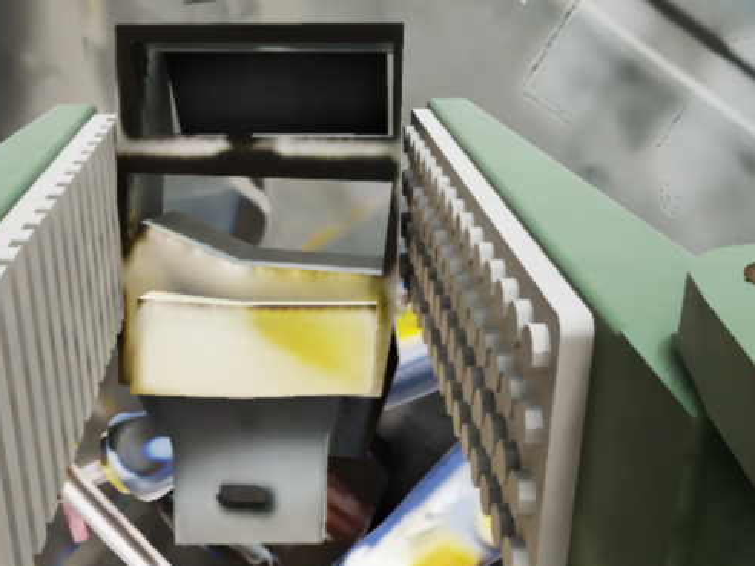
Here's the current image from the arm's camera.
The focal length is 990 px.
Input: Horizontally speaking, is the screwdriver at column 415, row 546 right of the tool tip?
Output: yes
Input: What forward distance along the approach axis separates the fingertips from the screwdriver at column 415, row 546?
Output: about 2 in
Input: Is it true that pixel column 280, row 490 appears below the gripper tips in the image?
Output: yes
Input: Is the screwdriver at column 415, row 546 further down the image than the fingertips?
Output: yes
